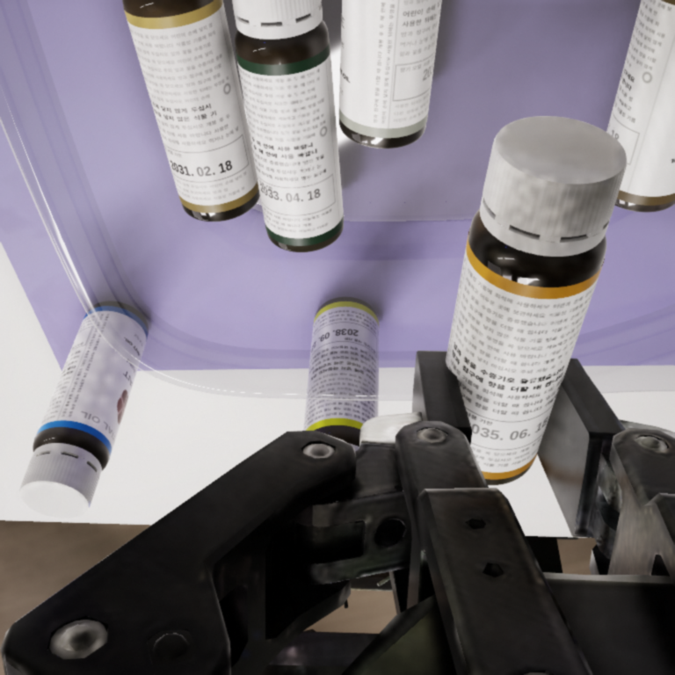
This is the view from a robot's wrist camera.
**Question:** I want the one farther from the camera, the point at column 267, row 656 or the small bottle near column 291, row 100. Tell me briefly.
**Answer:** The small bottle near column 291, row 100.

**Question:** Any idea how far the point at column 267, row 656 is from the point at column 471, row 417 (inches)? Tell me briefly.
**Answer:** Just about 2.5 inches.

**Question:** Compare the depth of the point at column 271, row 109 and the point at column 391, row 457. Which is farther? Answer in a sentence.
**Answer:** I'd go with the point at column 271, row 109.

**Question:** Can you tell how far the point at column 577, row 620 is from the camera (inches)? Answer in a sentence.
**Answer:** The point at column 577, row 620 sits about 3.5 inches away.

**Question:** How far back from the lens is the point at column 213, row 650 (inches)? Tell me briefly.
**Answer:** Roughly 3.1 inches from the viewpoint.

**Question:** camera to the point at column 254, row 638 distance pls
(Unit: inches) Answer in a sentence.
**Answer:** It's 4.2 inches away.

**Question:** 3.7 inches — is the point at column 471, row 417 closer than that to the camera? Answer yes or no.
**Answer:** No.

